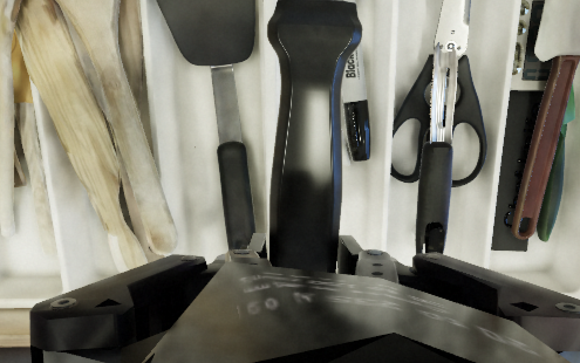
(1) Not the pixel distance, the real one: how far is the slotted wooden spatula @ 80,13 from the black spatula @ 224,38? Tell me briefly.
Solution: Roughly 10.5cm.
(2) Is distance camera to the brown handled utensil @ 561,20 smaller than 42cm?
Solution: yes
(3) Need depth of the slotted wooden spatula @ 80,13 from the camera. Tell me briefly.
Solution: Maybe 29.3cm.
